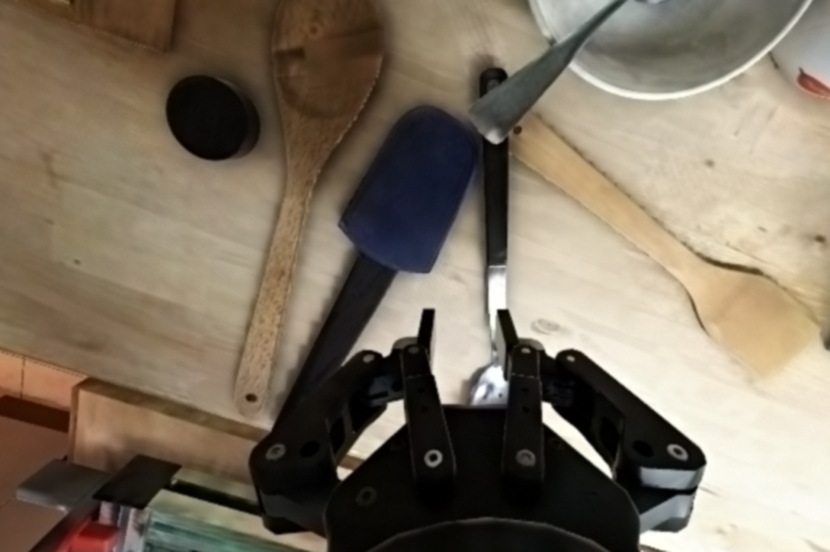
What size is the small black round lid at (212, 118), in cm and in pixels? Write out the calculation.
Actual size ≈ 5.0 cm
Endpoints: (212, 76), (212, 160)
Size in the image = 160 - 76 = 84 px
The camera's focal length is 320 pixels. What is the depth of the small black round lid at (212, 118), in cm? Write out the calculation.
Distance from the camera = focal length · actual size / size in the image = 320 · 5.0 / 84 = 19.0 cm
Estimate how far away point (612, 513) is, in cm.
8.3
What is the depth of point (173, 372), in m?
0.267
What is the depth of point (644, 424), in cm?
10.6
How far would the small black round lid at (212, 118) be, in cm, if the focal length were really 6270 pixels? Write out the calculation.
Distance from the camera = focal length · actual size / size in the image = 6270 · 5.0 / 84 = 373.2 cm
